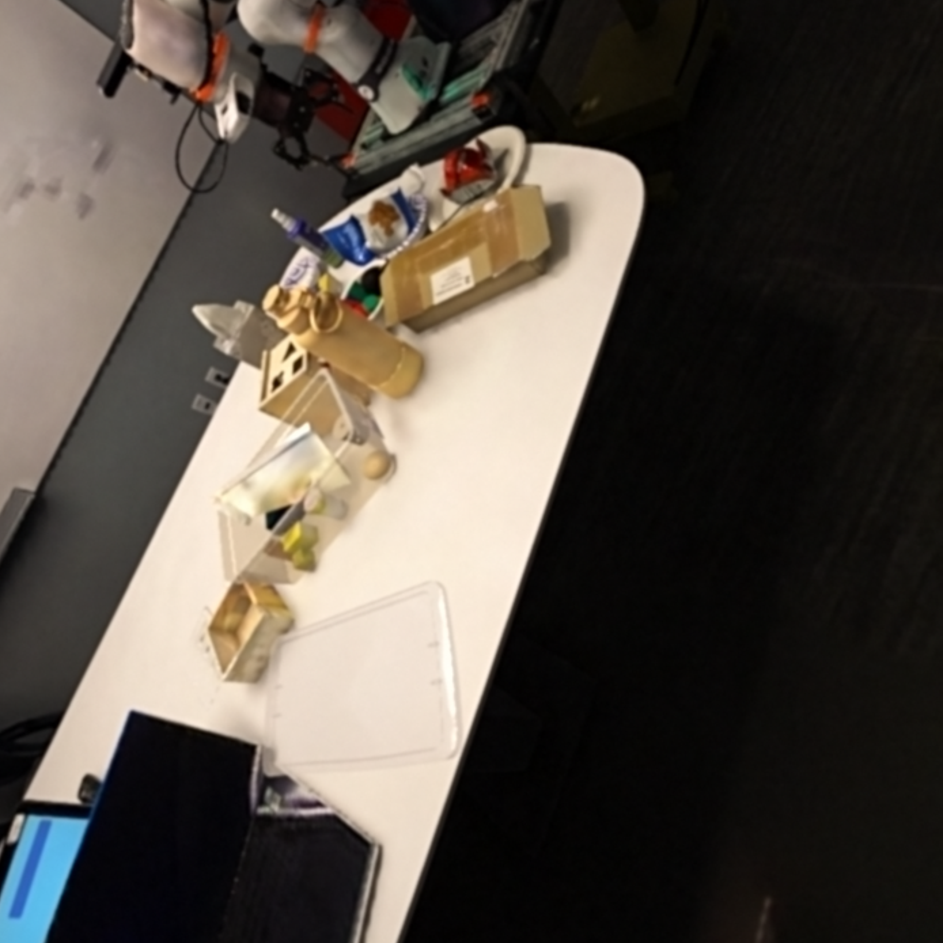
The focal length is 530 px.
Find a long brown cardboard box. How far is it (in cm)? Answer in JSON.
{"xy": [478, 239], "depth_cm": 78.5}
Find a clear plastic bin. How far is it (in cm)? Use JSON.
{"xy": [334, 502], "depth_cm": 79.2}
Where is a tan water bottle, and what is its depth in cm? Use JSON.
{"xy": [353, 344], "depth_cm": 78.6}
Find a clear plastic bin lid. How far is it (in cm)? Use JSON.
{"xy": [334, 671], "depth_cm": 72.4}
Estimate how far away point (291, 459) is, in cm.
87.4
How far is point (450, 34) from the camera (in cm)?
121.6
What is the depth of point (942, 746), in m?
0.83
